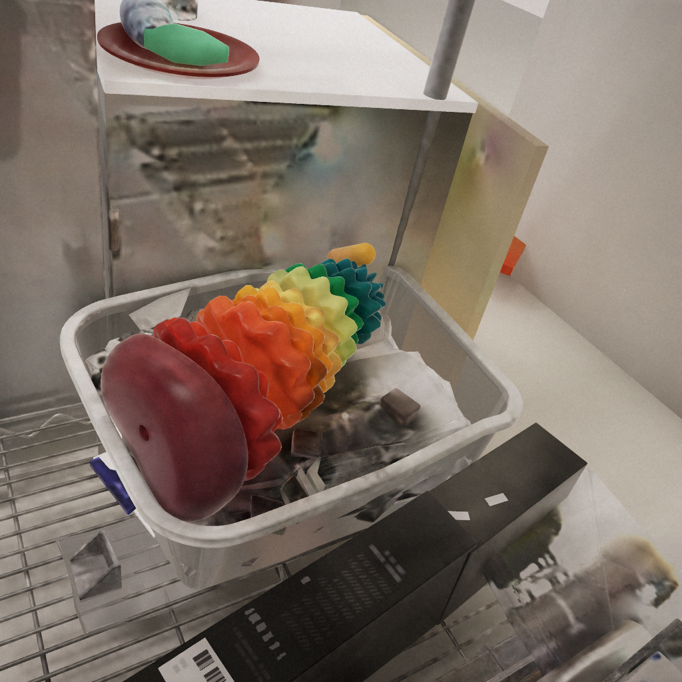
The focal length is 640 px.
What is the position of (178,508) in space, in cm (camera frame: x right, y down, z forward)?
(-11.8, 12.2, 46.9)

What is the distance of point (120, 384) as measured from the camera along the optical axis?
18.41 inches

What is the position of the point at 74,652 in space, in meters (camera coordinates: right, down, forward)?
(-0.273, 0.319, 0.659)

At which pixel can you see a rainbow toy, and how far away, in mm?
[282,345], 499 mm

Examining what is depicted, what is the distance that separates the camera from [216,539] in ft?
1.542

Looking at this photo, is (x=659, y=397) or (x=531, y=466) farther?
(x=659, y=397)

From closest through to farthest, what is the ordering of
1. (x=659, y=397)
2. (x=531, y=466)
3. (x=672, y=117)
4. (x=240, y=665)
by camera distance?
(x=240, y=665) < (x=531, y=466) < (x=672, y=117) < (x=659, y=397)

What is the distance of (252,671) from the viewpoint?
41.6cm

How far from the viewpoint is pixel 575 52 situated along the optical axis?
3.899ft

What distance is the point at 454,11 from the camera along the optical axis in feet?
2.075

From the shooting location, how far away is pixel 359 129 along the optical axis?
676mm

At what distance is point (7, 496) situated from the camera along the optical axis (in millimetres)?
780

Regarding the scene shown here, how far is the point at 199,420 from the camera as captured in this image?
0.436 metres

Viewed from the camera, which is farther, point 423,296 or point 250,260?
point 423,296

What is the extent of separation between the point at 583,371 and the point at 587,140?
1.421ft

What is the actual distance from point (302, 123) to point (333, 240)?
0.152m

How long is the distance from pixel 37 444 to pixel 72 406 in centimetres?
5.9
